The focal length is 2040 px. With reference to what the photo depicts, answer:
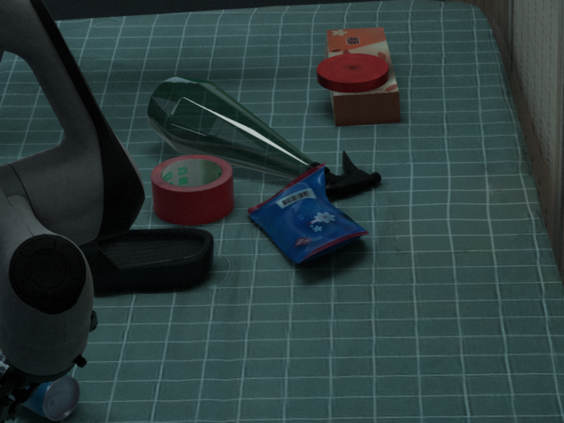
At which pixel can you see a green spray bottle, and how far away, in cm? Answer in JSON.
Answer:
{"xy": [229, 127], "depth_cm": 258.4}

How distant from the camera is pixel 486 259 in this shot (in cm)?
238.7

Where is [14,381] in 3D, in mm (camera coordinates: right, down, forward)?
(-265, 168, 2020)

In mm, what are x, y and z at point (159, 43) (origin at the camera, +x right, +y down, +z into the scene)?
(-180, -246, 2995)

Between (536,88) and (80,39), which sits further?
(80,39)

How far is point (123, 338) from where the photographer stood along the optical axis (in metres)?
2.266

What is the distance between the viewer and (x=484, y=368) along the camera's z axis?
2.180m

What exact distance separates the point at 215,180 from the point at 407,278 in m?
0.289

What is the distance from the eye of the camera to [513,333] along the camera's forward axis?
7.346 ft

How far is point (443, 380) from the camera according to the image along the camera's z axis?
7.095 feet

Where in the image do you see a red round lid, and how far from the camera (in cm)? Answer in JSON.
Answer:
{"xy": [352, 74], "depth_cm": 271.8}

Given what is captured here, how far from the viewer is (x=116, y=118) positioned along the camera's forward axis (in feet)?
9.099

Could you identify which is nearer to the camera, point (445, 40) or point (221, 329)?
point (221, 329)

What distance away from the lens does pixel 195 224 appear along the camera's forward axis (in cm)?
249.2

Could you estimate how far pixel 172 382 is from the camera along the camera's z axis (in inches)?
85.93

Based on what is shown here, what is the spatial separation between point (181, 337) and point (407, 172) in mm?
467

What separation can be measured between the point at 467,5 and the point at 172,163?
0.717 meters

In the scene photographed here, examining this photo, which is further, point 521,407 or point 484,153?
point 484,153

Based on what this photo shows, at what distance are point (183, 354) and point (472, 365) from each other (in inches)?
12.41

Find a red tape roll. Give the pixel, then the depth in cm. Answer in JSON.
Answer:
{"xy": [194, 185], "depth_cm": 256.5}
